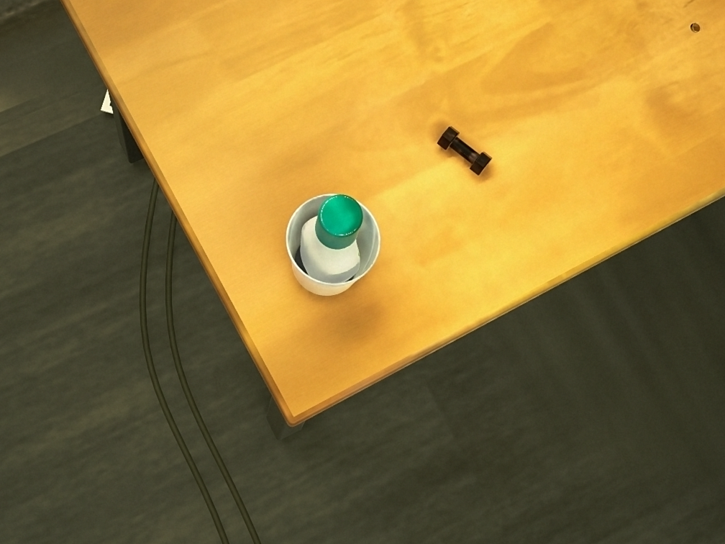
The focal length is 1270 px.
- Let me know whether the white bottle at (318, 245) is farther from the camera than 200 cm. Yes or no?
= No.
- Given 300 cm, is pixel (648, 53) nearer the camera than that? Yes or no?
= Yes.
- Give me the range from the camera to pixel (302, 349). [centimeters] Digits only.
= 109.7
